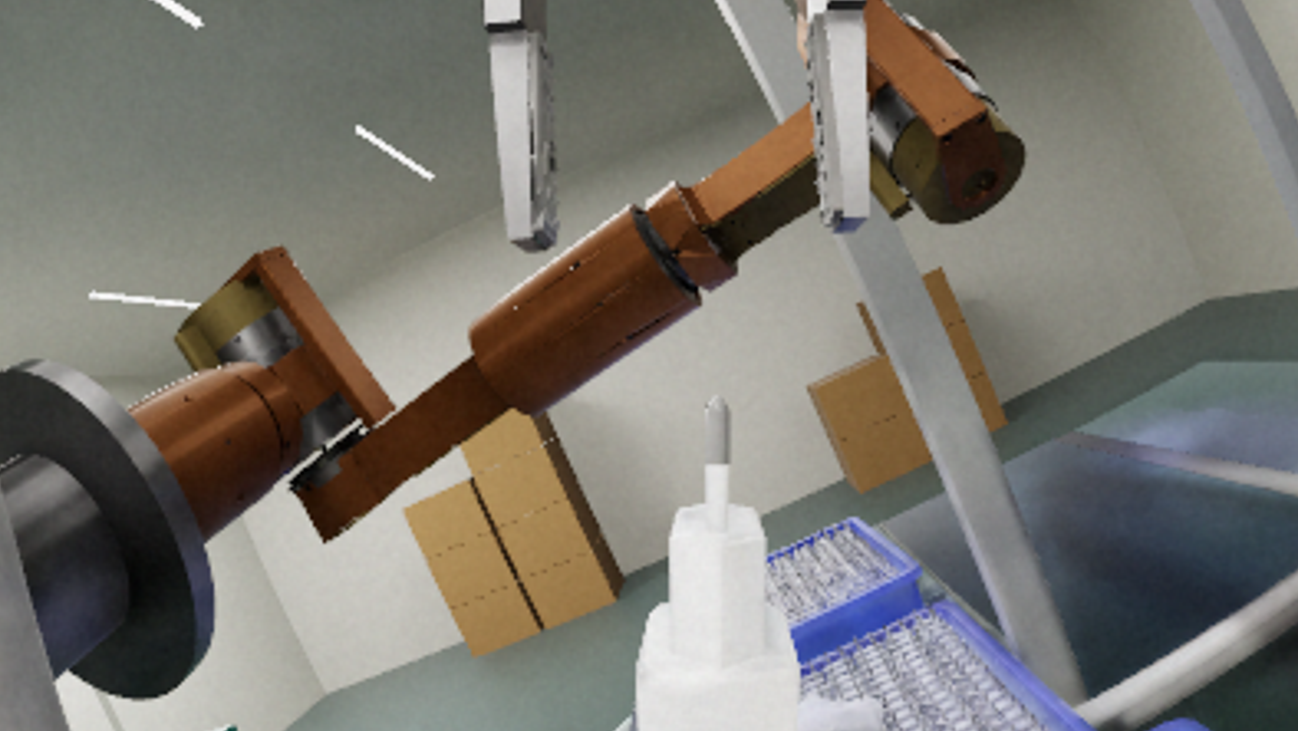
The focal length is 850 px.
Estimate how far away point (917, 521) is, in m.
1.687
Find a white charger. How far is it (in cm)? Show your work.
Position in the image: (723, 660)
Opposite edges: (636, 679), (800, 679)
Size in the image = 800 - 636 = 164 px
Real size ≈ 2.4 cm
Distance from the camera = focal length × real size / size in the image = 850 × 2.4 / 164 = 12.4 cm
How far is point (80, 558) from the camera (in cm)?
27.2
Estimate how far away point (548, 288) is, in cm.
43.7
